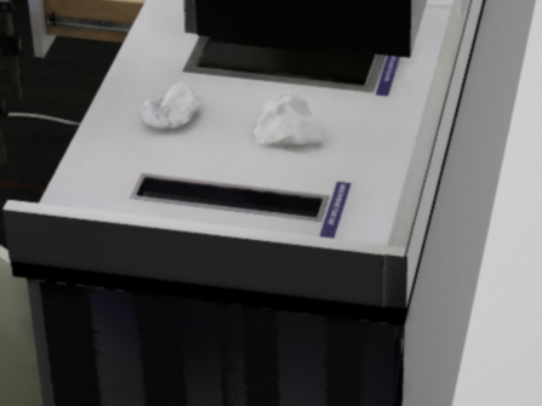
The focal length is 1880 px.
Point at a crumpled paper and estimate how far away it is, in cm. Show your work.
Pixel: (171, 118)
Edges: (146, 123), (195, 94)
Size in the image = √((195 - 146)² + (123 - 94)²) = 57 px
True size ≈ 10.3 cm
Distance from the camera = focal length × true size / size in the image = 1880 × 10.3 / 57 = 339.7 cm
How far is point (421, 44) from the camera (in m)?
3.490
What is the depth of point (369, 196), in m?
3.109
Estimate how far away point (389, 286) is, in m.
2.866
